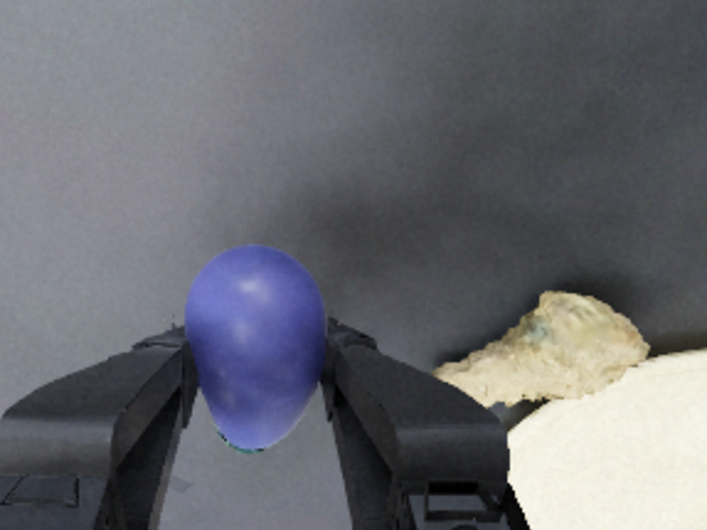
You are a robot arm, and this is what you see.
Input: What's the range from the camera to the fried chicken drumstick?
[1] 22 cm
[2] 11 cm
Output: [1] 22 cm
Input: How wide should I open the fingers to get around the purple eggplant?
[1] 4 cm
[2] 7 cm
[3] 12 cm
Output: [1] 4 cm
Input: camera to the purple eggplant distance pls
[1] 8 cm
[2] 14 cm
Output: [2] 14 cm
